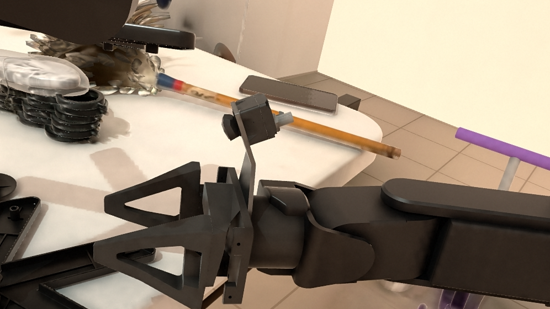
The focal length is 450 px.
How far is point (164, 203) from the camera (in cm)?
47.3
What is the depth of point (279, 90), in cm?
79.7
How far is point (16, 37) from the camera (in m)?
0.820
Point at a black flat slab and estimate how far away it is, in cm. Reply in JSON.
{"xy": [300, 92], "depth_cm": 80.7}
